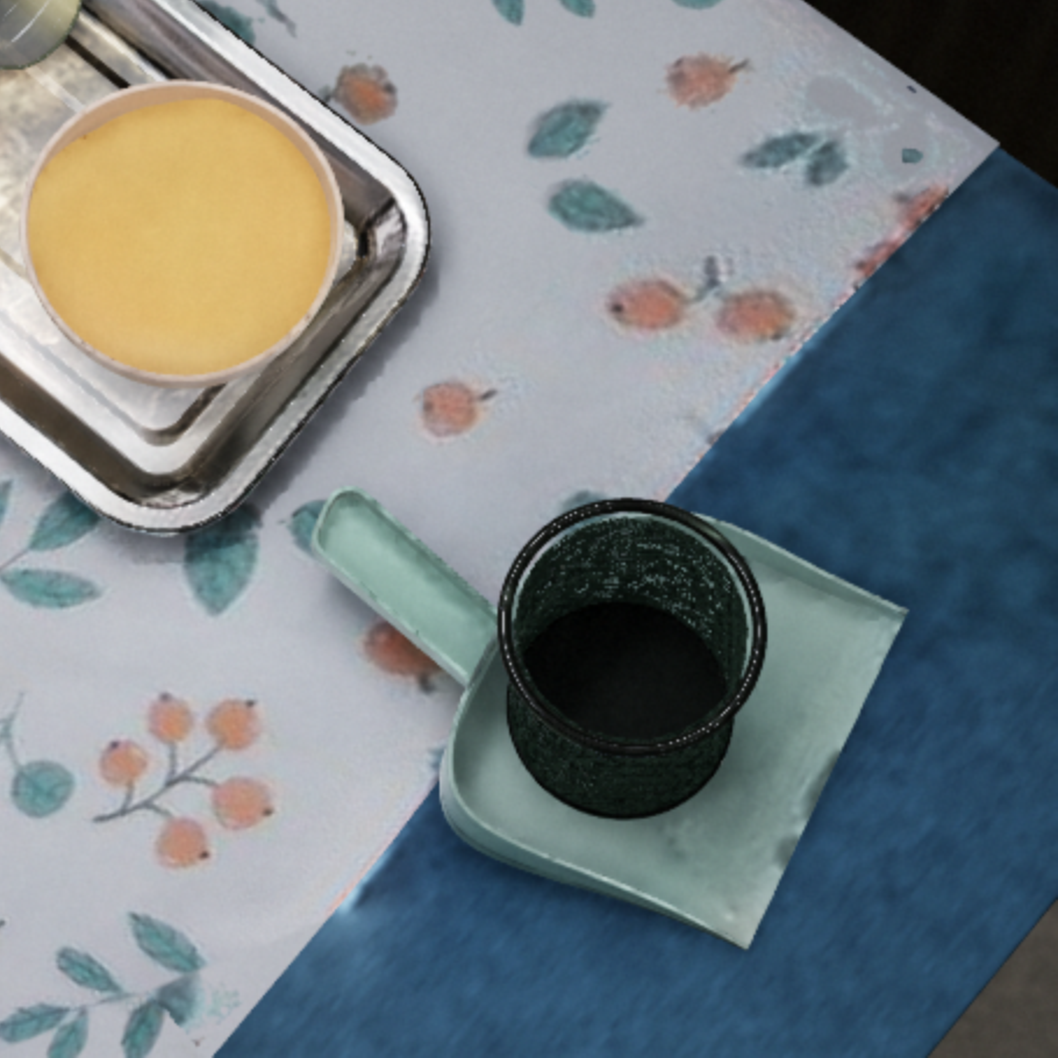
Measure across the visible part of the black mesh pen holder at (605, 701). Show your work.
Physical size: about 9.1 cm
Opposite edges: (502, 659), (764, 659)
Size in the image = 764 - 502 = 262 px
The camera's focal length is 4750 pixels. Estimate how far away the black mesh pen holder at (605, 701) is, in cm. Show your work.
Depth = focal length * physical size / size in the image = 4750 * 9.1 / 262 = 165.0 cm
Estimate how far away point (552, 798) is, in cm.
172.7
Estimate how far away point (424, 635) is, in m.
1.706
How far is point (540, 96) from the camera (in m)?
1.821
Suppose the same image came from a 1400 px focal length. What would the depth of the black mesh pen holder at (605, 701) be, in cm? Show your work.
Depth = focal length * physical size / size in the image = 1400 * 9.1 / 262 = 48.6 cm
